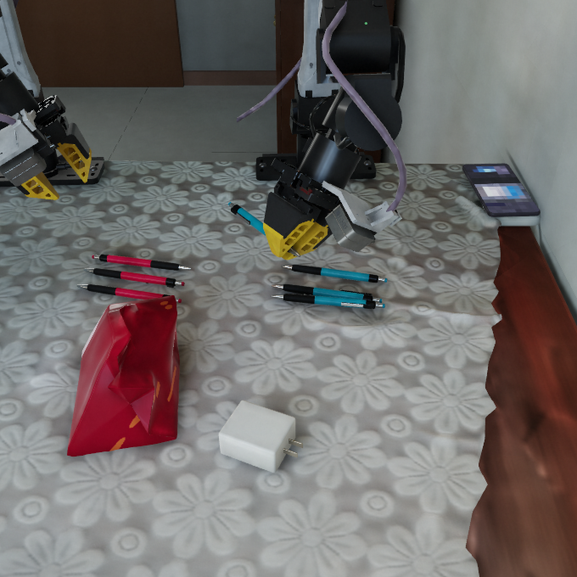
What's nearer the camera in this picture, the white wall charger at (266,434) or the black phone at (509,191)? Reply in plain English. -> Looks like the white wall charger.
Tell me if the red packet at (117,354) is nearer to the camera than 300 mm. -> No.
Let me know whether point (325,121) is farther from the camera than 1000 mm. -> No.
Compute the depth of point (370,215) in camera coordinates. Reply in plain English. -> About 703 mm from the camera.
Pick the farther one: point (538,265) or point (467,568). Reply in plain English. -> Point (538,265) is the farther one.
